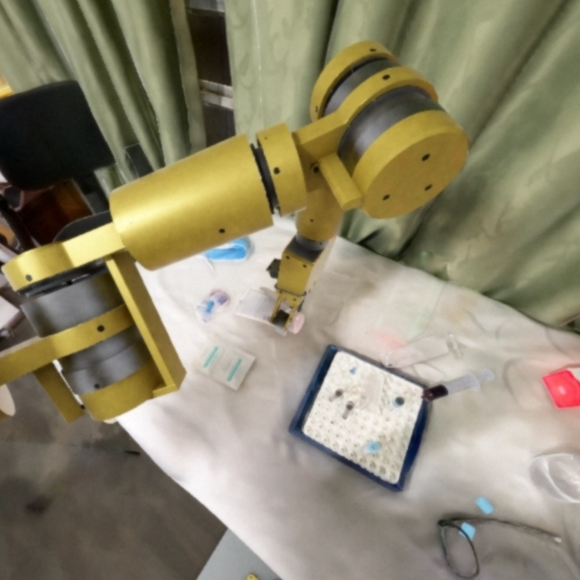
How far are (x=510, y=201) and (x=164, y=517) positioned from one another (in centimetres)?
127.6

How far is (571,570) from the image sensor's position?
0.43m

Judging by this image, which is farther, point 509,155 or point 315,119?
point 509,155

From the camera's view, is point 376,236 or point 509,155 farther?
point 376,236

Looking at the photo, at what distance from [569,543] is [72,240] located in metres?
0.72

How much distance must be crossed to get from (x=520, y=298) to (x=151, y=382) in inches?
28.61

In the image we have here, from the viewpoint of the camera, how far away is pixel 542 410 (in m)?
0.55

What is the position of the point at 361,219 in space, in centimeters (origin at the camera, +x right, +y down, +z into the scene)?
(14.9, -15.8, 75.1)

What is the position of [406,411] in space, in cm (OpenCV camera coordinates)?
(18.2, 21.3, 50.8)

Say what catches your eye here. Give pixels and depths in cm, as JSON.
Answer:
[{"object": "cream tube", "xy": [263, 302], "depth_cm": 57.8}, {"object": "dark blue tray", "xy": [409, 459], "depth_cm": 47.1}, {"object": "white tube rack", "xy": [334, 437], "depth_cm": 47.2}]

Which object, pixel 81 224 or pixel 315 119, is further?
pixel 81 224

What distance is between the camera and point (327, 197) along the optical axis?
287 mm

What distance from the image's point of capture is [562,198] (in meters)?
0.51

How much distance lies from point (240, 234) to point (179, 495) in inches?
44.64

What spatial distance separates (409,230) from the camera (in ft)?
2.24

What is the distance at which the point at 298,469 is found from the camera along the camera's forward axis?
17.98 inches

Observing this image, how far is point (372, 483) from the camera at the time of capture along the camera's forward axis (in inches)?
18.08

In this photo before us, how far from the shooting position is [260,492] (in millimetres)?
431
